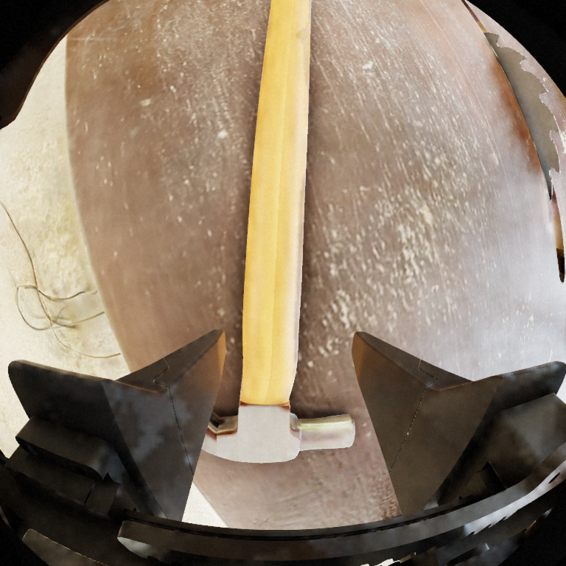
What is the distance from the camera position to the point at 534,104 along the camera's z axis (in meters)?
0.147

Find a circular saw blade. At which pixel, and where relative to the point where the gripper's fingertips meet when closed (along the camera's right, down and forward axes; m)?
(521, 85), offset (0.228, -0.216, 0.039)

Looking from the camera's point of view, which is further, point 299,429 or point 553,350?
point 553,350

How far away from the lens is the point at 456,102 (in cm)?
16.1

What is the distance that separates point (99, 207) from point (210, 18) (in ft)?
0.563

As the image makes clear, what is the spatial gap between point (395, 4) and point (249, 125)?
19.3cm

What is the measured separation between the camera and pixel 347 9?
147mm

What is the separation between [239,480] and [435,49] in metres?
0.400

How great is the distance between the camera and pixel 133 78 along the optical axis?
5.84 inches

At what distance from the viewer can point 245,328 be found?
0.155m

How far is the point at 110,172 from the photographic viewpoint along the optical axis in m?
0.157

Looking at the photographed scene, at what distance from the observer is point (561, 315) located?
0.189 meters

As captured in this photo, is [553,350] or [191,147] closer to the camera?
[191,147]

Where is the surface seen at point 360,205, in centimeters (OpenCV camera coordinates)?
(4.9, -4.9, 16.8)

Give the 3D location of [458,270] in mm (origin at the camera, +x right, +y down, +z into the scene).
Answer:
(128, -9, 176)

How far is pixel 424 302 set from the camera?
0.583 ft

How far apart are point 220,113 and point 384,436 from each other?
0.193 metres
